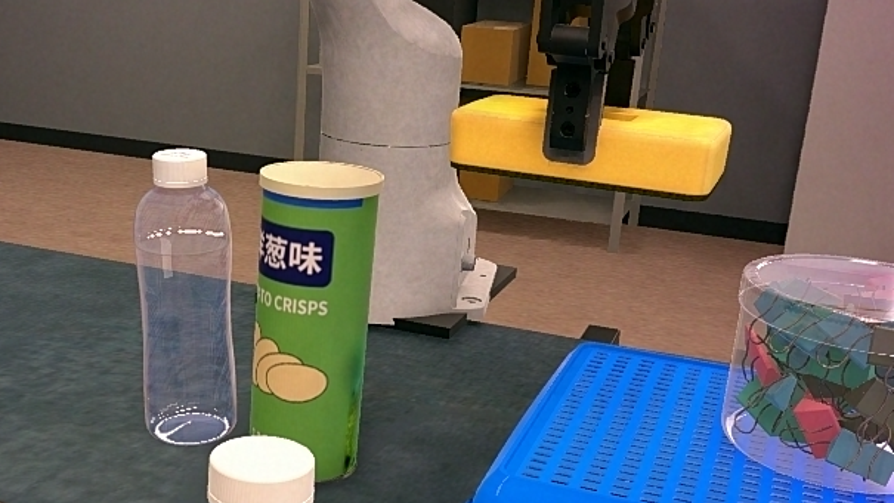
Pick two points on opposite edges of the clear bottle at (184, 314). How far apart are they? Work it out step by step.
Real size ≈ 5.2 cm
Edges: (142, 316), (230, 313)
Size in pixels = sqrt((230 - 142)^2 + (316 - 313)^2) = 88 px
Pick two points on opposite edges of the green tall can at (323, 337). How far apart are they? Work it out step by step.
Real size ≈ 6.4 cm
Edges: (254, 334), (366, 340)
Size in pixels = sqrt((366 - 254)^2 + (340 - 334)^2) = 112 px
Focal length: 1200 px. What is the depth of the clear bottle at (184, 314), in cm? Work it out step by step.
Distance = focal length * real size / size in pixels = 1200 * 5.2 / 88 = 70.9 cm
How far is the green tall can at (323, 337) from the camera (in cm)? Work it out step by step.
Distance = focal length * real size / size in pixels = 1200 * 6.4 / 112 = 68.6 cm
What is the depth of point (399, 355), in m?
0.903
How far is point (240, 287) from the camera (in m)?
1.047
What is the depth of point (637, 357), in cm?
62.7
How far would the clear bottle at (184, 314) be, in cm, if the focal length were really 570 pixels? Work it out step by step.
Distance = focal length * real size / size in pixels = 570 * 5.2 / 88 = 33.7 cm
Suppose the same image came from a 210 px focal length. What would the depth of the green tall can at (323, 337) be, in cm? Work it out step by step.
Distance = focal length * real size / size in pixels = 210 * 6.4 / 112 = 12.0 cm
